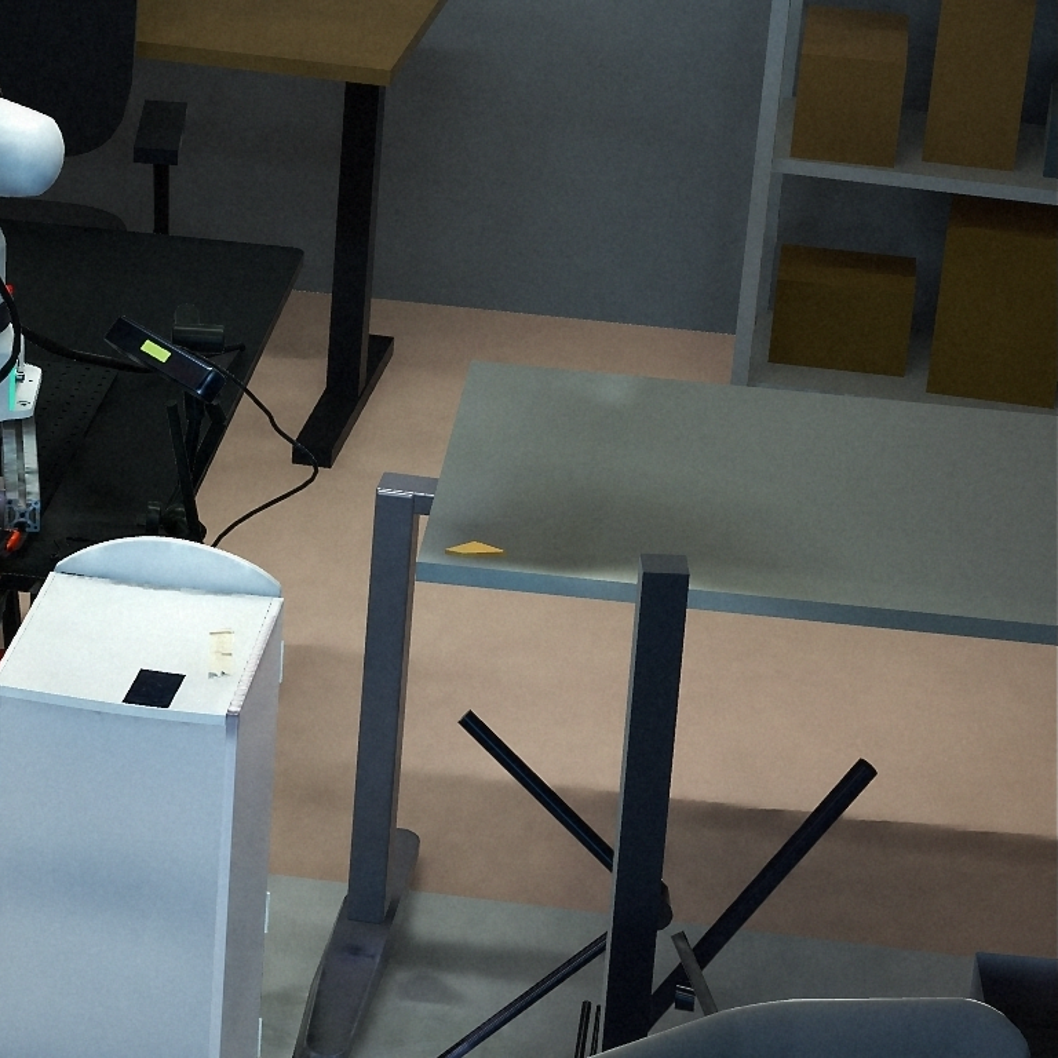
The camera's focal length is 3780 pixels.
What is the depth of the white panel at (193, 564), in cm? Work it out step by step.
Physical size ≈ 20.9 cm
Edge pixels: (77, 551), (268, 573)
Size in the image = sqrt((268 - 77)^2 + (573 - 551)^2) = 192 px
Distance from the camera = focal length * physical size / size in the image = 3780 * 20.9 / 192 = 411.5 cm
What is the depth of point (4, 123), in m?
4.345
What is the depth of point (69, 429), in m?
4.648
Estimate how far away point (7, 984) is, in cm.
396.6
